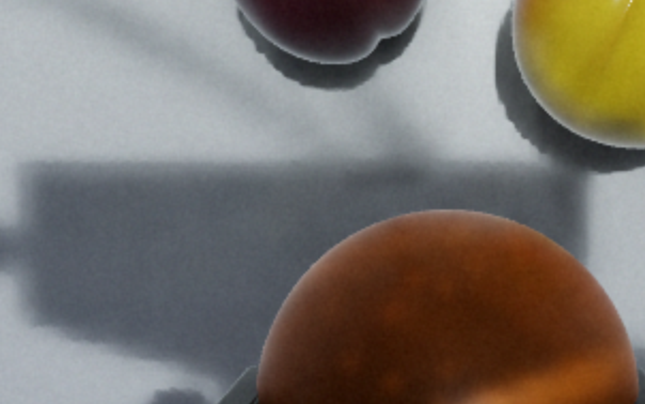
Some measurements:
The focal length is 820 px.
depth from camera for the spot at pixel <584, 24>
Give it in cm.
That's 16.6 centimetres.
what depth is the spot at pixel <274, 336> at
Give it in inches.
It's about 5.8 inches away.
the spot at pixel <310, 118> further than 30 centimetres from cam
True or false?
False
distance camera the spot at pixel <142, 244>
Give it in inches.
About 9.6 inches.
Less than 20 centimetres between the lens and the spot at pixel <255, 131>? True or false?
False
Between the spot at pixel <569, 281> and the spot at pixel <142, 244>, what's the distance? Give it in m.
Somewhere around 0.143 metres.
